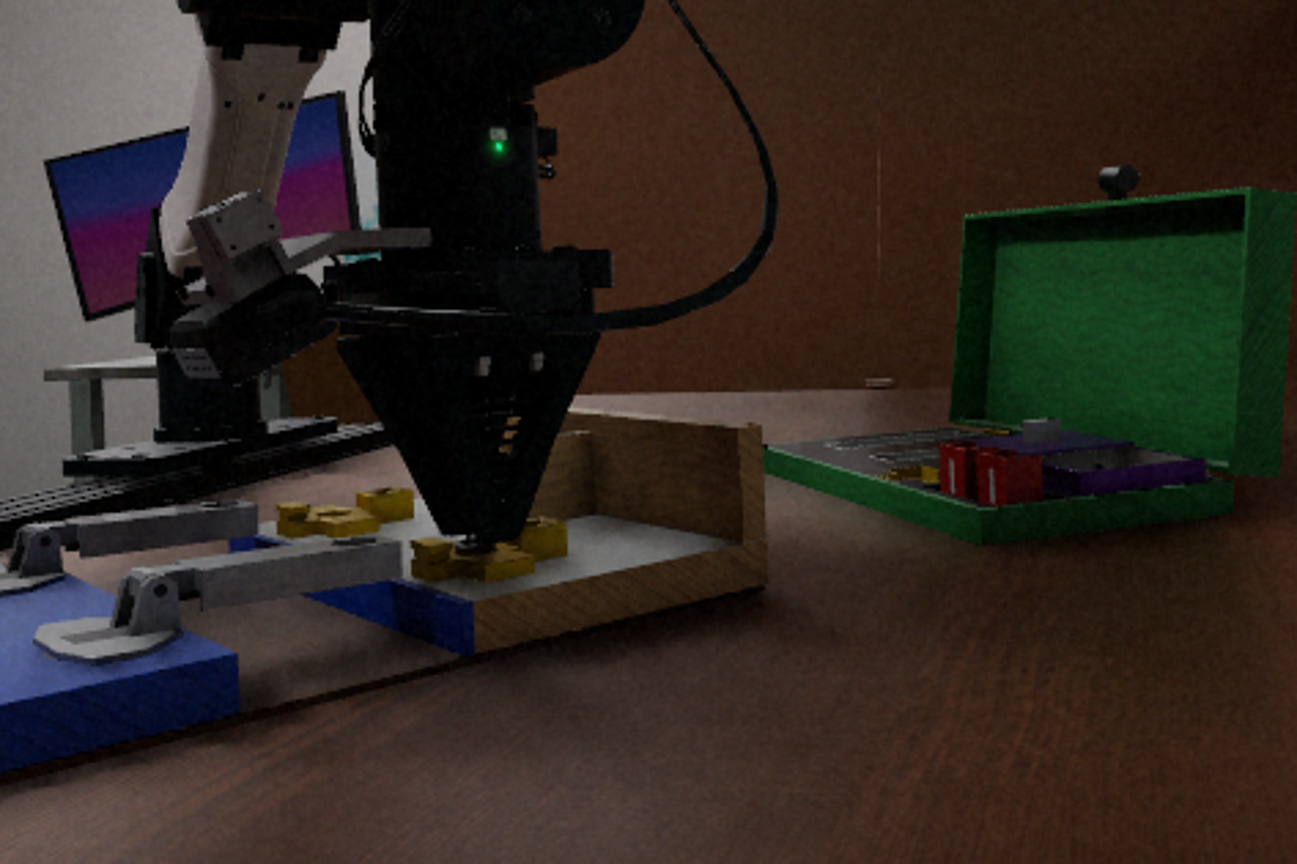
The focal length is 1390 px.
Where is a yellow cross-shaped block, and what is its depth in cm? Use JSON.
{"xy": [538, 533], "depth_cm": 51.3}
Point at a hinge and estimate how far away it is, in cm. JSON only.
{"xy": [141, 637], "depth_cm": 41.5}
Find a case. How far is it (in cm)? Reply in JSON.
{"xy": [1035, 325], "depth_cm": 86.7}
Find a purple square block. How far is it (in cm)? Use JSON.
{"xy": [1065, 456], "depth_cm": 70.2}
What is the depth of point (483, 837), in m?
0.317
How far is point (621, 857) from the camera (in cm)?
30.3
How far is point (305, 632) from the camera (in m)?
0.496
